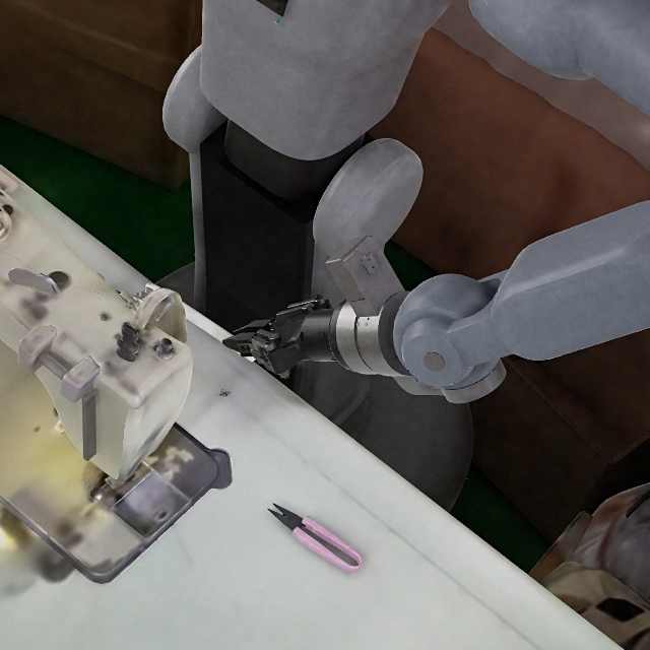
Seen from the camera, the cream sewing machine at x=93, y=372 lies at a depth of 1.27 m.
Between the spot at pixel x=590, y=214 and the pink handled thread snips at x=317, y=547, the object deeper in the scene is the spot at pixel x=590, y=214.
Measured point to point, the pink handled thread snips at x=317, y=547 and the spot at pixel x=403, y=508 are 0.11 m apart.
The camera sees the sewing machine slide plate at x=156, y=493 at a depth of 1.47 m.
